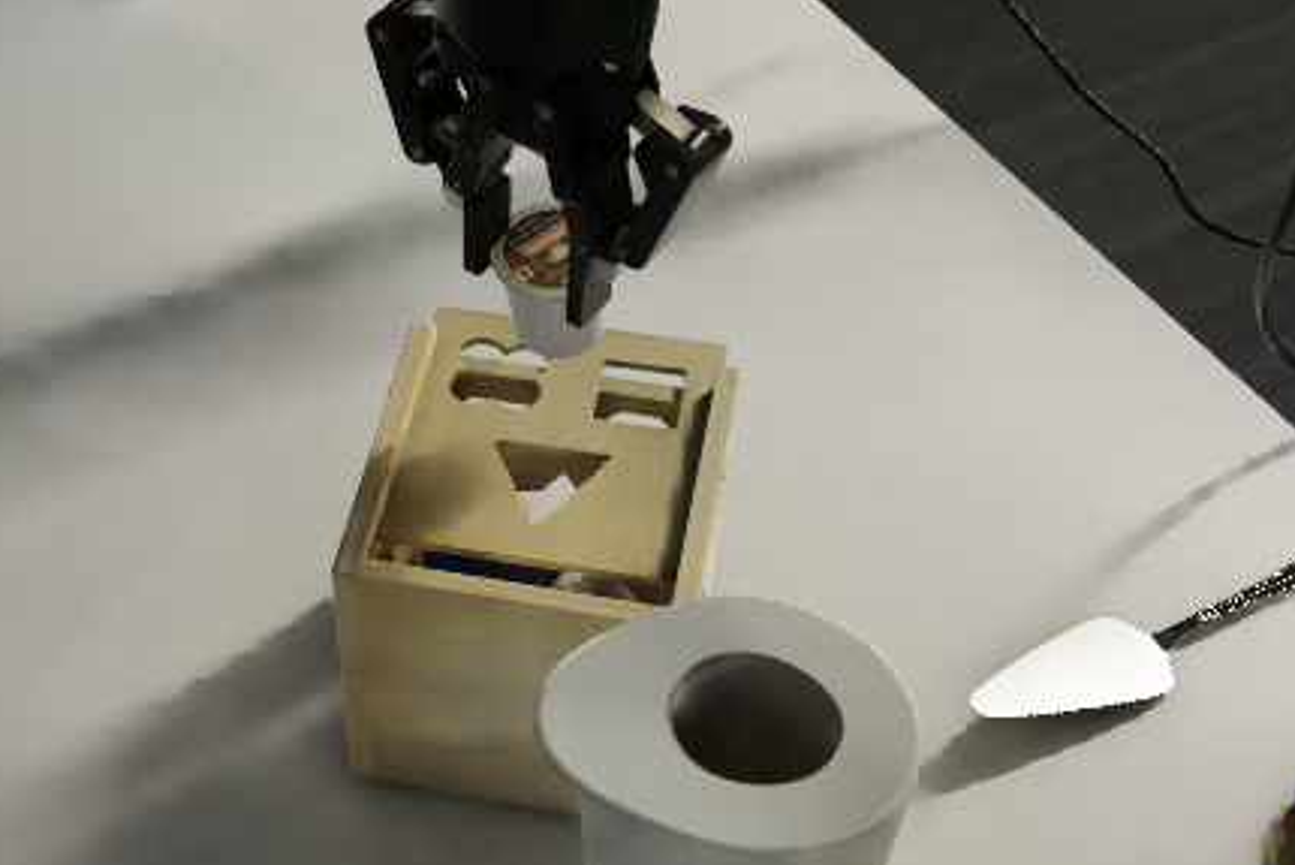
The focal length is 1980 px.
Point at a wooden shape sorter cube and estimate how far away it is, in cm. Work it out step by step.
Position in the image: (429, 486)
Endpoints: (343, 531), (710, 588)
Apparent size = sqrt((710 - 343)^2 + (588 - 531)^2) = 371 px
Real size: about 14.3 cm
Distance = focal length * real size / apparent size = 1980 * 14.3 / 371 = 76.3 cm
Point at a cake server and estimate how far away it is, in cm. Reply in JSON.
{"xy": [1064, 679], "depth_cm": 87.6}
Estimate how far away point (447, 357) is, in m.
0.840
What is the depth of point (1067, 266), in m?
1.061
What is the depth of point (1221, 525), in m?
0.949
